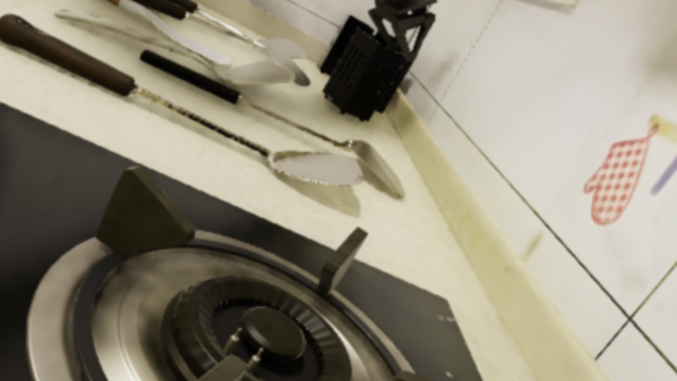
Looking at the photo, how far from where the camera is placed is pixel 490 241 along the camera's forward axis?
0.650m

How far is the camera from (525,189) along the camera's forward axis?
0.658 metres

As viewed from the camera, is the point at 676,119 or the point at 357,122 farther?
the point at 357,122

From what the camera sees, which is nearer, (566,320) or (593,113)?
(566,320)

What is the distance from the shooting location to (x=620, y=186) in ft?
1.729

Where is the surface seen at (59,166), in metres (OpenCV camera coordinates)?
(-0.188, -0.016, 0.394)

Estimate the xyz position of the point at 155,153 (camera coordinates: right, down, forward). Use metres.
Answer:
(-0.156, -0.031, 0.504)

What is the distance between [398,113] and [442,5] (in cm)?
26.8

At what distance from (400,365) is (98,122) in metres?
0.318

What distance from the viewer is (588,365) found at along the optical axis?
45.5cm

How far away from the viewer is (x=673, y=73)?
528 millimetres

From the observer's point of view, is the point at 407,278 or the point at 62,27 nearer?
the point at 407,278

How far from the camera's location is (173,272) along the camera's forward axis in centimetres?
34.4

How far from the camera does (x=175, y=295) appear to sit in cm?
32.6

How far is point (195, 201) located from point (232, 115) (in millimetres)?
271

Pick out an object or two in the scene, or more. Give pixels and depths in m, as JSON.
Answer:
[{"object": "metal spatula", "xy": [361, 146], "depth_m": 0.746}, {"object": "pan support", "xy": [149, 228], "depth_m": 0.323}, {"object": "black utensil holder", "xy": [349, 63], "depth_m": 1.044}]

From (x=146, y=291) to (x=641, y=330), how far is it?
0.347 meters

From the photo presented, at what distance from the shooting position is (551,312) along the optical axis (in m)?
0.516
